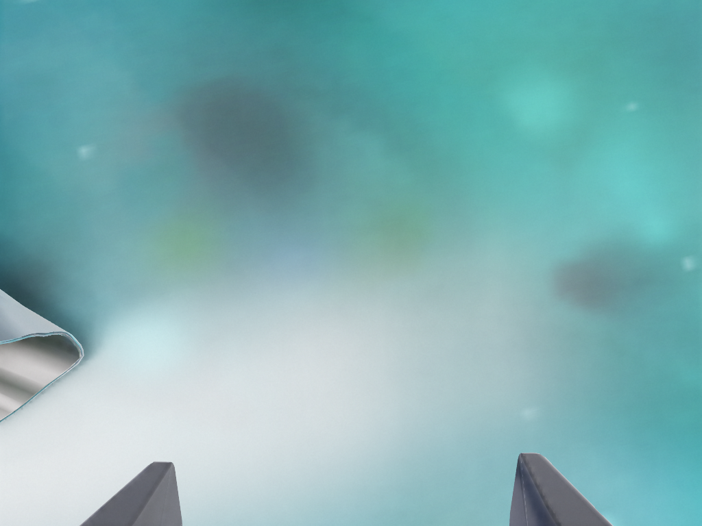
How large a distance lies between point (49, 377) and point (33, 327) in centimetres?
3.1

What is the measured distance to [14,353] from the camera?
22.8 centimetres

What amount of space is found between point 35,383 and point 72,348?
1.7cm

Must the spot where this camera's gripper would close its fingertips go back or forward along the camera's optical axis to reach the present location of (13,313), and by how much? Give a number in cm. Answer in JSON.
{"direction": "forward", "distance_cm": 9.0}

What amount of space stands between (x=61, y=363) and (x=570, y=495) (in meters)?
0.172

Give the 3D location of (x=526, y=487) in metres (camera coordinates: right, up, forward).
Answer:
(0.023, -0.029, 0.102)

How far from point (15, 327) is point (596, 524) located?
0.157 meters

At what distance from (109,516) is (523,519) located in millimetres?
52

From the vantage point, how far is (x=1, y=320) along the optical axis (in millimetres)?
197

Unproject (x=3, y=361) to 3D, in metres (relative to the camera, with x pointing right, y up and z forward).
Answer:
(-0.100, -0.029, 0.228)

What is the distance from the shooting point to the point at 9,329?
0.195 m

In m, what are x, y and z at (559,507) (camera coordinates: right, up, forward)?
(0.024, -0.028, 0.090)

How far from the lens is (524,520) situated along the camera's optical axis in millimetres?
103

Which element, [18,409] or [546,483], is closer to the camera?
[546,483]

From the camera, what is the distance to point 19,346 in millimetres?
227

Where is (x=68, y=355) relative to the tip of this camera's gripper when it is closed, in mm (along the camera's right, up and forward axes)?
(-79, 6, 113)

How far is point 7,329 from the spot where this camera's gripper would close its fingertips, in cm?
11.8

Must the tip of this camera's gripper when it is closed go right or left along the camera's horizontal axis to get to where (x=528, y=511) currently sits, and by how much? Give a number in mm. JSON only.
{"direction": "right", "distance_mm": 23}

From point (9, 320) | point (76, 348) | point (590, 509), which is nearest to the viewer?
point (590, 509)

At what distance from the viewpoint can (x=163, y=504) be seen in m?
0.105

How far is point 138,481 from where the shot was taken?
4.01 inches

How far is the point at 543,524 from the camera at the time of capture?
0.092 meters

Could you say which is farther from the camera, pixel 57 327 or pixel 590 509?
pixel 57 327

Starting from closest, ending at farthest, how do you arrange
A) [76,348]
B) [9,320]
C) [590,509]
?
1. [590,509]
2. [9,320]
3. [76,348]

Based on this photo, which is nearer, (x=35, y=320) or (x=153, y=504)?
(x=153, y=504)

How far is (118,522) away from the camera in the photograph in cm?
9.1
